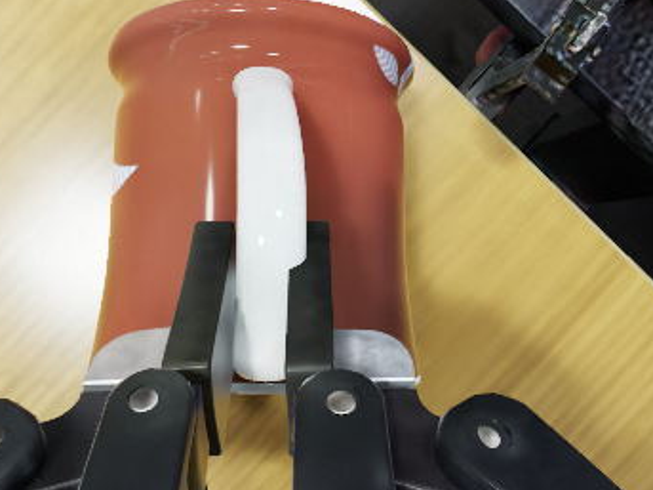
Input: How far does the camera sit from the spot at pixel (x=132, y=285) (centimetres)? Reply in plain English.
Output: Relative to the camera, the spot at pixel (x=132, y=285) sits at a depth of 16 cm.
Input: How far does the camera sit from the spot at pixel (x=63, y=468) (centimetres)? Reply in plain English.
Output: Relative to the camera, the spot at pixel (x=63, y=468) sits at a depth of 9 cm.
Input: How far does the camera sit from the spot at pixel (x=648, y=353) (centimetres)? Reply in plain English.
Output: Relative to the camera, the spot at pixel (x=648, y=353) sits at a depth of 27 cm.
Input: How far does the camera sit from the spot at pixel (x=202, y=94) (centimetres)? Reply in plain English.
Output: Relative to the camera, the spot at pixel (x=202, y=94) sits at a depth of 16 cm.
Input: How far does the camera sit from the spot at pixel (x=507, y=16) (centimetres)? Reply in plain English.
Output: Relative to the camera, the spot at pixel (x=507, y=16) sits at a depth of 26 cm.
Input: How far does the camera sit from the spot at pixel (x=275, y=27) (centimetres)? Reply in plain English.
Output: Relative to the camera, the spot at pixel (x=275, y=27) sits at a depth of 16 cm.
